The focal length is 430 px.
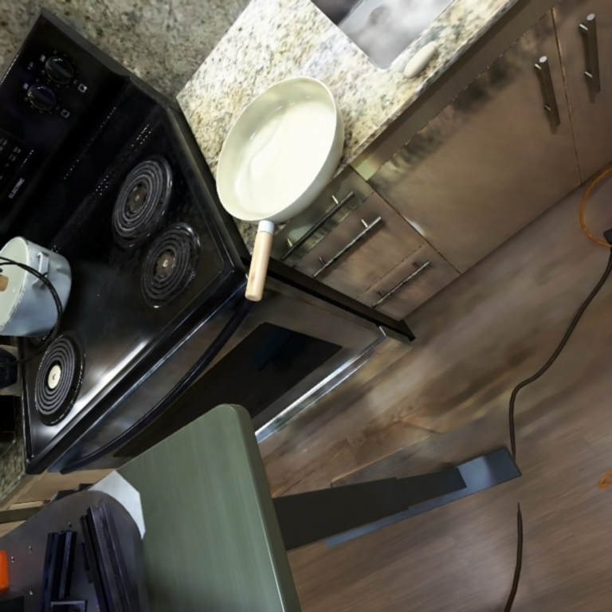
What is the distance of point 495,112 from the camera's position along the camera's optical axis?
848 mm

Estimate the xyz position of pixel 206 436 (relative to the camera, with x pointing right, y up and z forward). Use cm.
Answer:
(-8.3, -10.9, 35.9)

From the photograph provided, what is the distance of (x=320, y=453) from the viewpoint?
1603mm

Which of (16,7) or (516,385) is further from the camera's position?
(516,385)

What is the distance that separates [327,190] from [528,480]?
99.0 cm

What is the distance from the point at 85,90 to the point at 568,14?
958 millimetres

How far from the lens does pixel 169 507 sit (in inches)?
14.36

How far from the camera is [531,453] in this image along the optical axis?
1212 millimetres

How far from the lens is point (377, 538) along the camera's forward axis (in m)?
1.408

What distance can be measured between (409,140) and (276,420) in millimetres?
963

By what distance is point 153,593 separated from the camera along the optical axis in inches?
13.86

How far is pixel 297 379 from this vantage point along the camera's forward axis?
121.8cm

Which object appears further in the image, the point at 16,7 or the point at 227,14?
the point at 227,14

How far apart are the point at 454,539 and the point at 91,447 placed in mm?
1048

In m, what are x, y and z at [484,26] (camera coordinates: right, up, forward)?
(0.273, 0.427, 0.657)

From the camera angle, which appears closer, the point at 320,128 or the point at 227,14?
the point at 320,128

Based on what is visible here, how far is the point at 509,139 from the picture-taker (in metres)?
0.929
